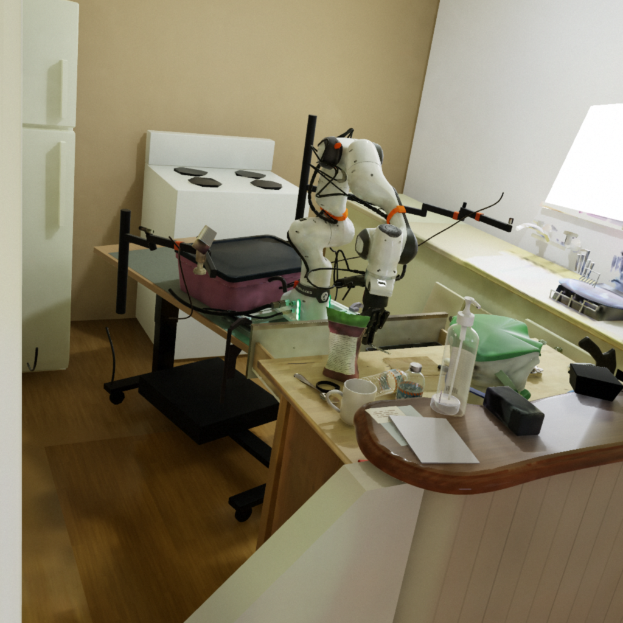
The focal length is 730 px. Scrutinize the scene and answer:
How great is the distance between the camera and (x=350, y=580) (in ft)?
4.721

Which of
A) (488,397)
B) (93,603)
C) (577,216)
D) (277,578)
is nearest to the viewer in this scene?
(277,578)

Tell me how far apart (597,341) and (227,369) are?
4.593 feet

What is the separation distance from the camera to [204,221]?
146.76 inches

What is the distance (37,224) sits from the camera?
3288 millimetres

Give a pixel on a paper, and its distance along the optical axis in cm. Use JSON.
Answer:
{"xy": [429, 435], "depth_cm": 149.3}

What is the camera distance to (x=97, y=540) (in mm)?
2602

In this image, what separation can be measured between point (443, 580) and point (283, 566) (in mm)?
439

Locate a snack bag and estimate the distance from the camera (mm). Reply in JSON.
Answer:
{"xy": [350, 343], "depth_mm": 1983}

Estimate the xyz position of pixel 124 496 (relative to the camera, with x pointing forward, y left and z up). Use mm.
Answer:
(2851, 730, -722)

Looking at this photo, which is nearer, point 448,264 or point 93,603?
point 93,603

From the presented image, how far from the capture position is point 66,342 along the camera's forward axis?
356.2 centimetres

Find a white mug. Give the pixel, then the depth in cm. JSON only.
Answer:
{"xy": [362, 390], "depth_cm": 184.1}

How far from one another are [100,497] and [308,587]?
5.440 ft

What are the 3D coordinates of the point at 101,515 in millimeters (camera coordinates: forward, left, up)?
(2729, 784, -762)

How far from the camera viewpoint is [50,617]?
2.256 metres

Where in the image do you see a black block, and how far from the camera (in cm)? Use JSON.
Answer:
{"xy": [507, 406], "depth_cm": 157.9}

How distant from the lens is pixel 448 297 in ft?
11.600

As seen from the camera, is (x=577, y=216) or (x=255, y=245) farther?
(x=577, y=216)

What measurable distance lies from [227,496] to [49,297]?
1.306 meters

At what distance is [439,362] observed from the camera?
88.43 inches
